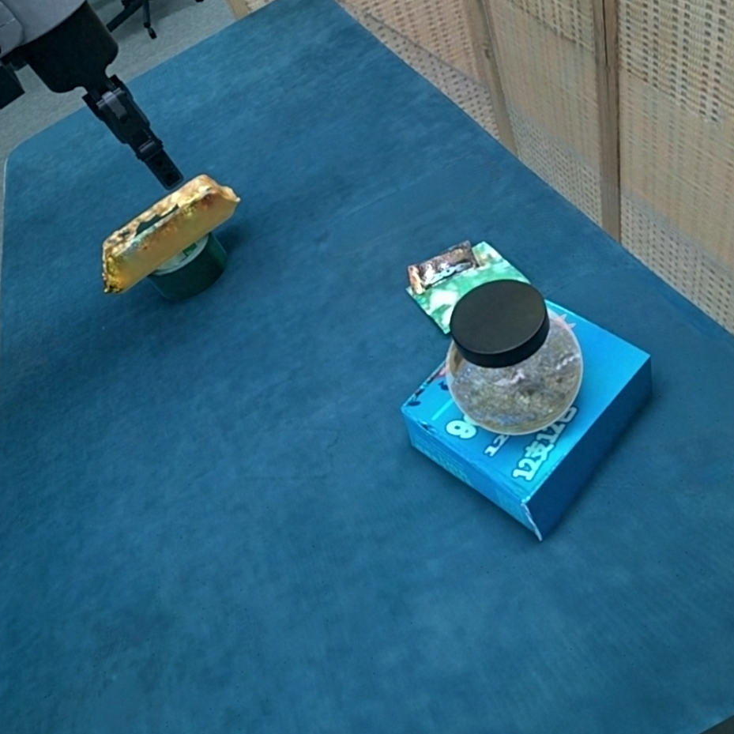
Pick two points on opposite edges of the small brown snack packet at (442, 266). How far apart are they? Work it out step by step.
Actual span ≈ 7.3 cm
Edges: (410, 281), (473, 253)
Span in pixels = √((473 − 410)² + (281 − 253)²) = 69 px
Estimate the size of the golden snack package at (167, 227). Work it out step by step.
Actual span ≈ 18.1 cm
Edges: (102, 274), (225, 187)
Span in pixels = √((225 − 102)² + (274 − 187)²) = 151 px
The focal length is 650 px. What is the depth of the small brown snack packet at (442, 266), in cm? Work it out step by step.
Depth = focal length × actual span / span in pixels = 650 × 7.3 / 69 = 68.8 cm
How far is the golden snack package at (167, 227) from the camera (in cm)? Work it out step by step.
Depth = focal length × actual span / span in pixels = 650 × 18.1 / 151 = 77.9 cm
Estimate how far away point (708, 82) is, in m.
0.86
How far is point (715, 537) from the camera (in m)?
0.46
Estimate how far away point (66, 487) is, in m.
0.70
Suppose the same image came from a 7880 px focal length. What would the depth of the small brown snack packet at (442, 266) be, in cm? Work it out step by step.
Depth = focal length × actual span / span in pixels = 7880 × 7.3 / 69 = 833.7 cm
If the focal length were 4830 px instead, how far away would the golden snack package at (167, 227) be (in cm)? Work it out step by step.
Depth = focal length × actual span / span in pixels = 4830 × 18.1 / 151 = 579.0 cm
